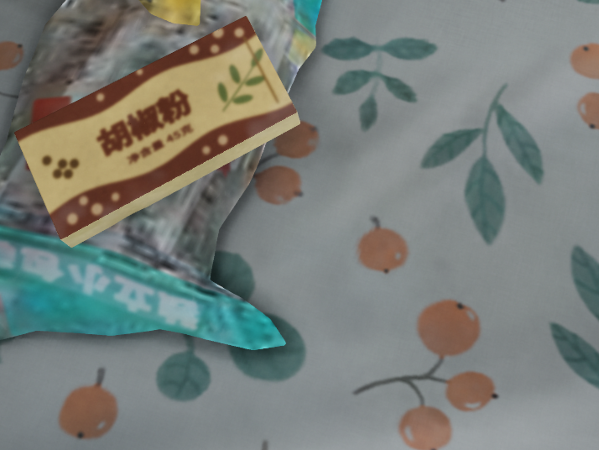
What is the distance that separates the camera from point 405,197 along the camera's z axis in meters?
0.500

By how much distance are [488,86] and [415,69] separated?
0.039 m

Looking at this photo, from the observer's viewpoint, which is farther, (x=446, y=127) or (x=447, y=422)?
(x=446, y=127)

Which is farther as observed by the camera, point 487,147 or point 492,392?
point 487,147

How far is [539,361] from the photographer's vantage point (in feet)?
1.535

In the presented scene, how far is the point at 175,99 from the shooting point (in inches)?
18.27

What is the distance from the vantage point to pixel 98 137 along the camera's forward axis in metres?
0.463

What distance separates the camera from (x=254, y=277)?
484 mm

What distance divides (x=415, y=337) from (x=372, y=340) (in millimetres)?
20

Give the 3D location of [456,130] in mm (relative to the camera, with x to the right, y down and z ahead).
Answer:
(80, -48, 514)

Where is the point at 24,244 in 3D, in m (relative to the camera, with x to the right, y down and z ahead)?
(-0.126, 0.009, 0.472)

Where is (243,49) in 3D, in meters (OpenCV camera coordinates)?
(-0.026, -0.080, 0.467)

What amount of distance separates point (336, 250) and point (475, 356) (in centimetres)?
8.3

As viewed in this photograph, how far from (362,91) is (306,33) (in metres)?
0.041

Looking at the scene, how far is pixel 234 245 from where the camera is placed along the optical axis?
1.608 feet

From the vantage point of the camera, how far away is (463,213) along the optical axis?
0.496 metres

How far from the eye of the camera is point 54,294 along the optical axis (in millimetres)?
468

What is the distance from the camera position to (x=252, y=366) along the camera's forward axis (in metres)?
0.467

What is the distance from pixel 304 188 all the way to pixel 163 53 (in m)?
0.094

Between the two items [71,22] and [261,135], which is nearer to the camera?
[261,135]

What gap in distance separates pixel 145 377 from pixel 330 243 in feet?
0.351
